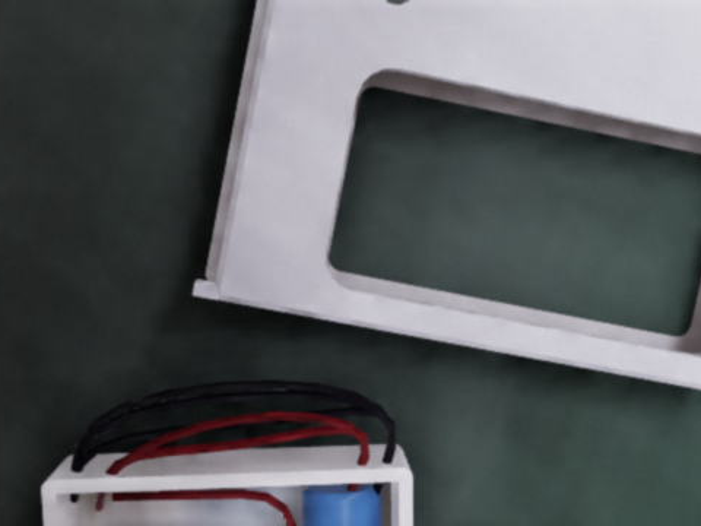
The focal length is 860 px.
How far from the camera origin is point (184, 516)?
6.21 inches

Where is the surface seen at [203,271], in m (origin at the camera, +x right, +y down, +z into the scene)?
(-0.027, 0.001, 0.156)

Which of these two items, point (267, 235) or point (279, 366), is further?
point (279, 366)

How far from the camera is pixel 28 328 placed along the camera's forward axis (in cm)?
15.5

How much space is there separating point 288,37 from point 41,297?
6.6 centimetres

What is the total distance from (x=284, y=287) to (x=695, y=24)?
7.9 cm

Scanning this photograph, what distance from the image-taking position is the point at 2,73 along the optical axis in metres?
0.151

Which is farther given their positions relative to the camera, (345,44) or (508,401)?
(508,401)

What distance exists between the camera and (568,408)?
6.39 inches

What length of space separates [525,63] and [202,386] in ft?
0.248

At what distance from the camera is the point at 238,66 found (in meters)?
0.154

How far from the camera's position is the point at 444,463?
16.2 cm

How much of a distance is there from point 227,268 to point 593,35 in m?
0.070

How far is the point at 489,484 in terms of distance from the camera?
0.162 m

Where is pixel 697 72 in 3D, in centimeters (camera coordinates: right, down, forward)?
(5.7, -3.1, 14.1)

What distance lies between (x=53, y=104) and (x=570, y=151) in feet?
0.308

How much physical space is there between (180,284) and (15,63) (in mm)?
49

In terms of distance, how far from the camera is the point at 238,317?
157 millimetres

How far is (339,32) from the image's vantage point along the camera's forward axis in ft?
0.443

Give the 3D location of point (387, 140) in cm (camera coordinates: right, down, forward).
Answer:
(0.7, -2.2, 15.6)

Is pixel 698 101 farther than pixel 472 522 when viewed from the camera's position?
No
